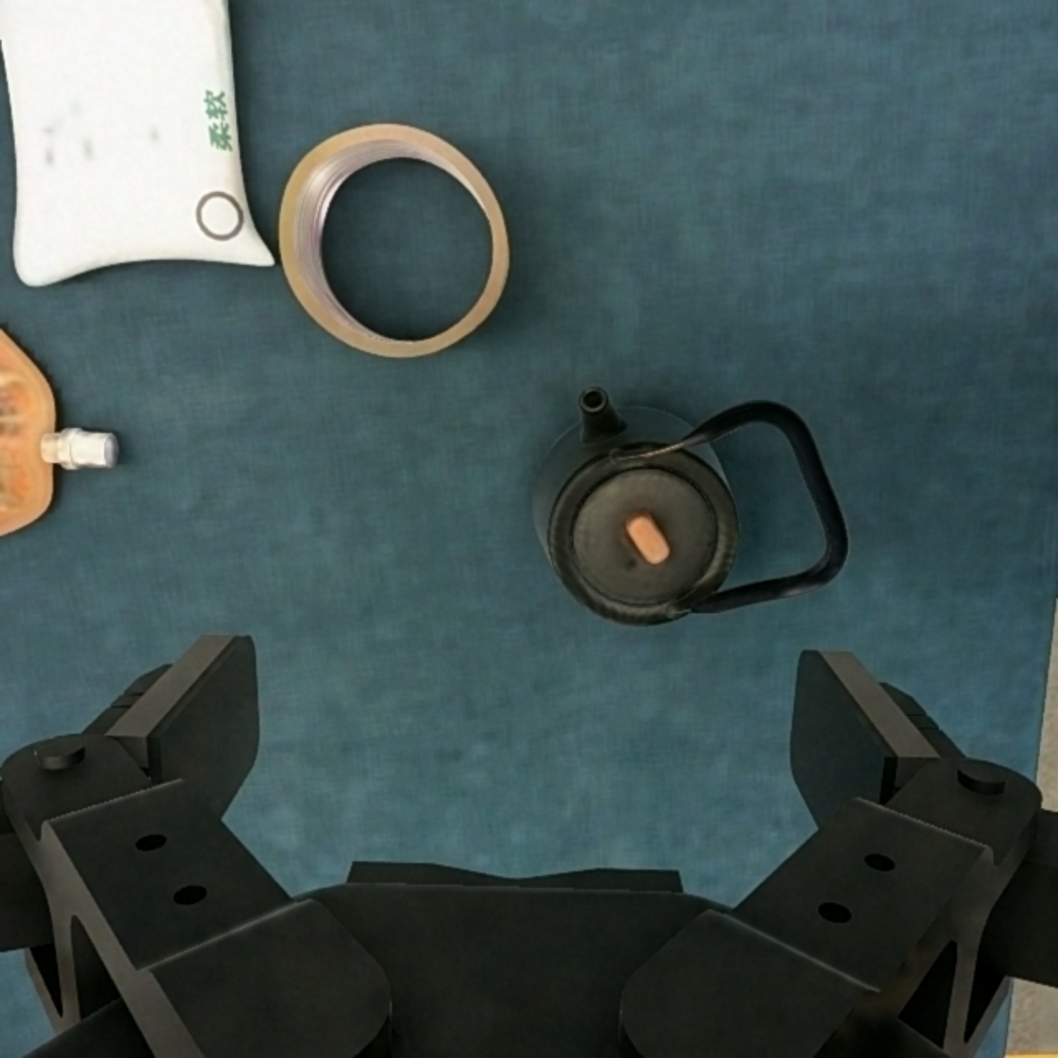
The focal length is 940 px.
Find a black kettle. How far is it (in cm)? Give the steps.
Position in the image: (604, 447)
Edge pixels: (532, 500), (846, 524)
Size in pixels = sqrt((846 - 532)^2 + (524 - 500)^2) = 315 px
Actual size: about 13.2 cm
Distance = focal length * actual size / size in pixels = 940 * 13.2 / 315 = 39.4 cm
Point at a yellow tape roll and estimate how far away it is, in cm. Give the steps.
Position in the image: (339, 156)
Edge pixels: (394, 124), (394, 356)
Size in pixels = 356 - 124 = 232 px
Actual size: about 8.6 cm
Distance = focal length * actual size / size in pixels = 940 * 8.6 / 232 = 34.8 cm
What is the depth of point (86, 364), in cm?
43.3
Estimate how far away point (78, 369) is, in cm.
43.3
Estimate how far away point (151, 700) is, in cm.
12.0
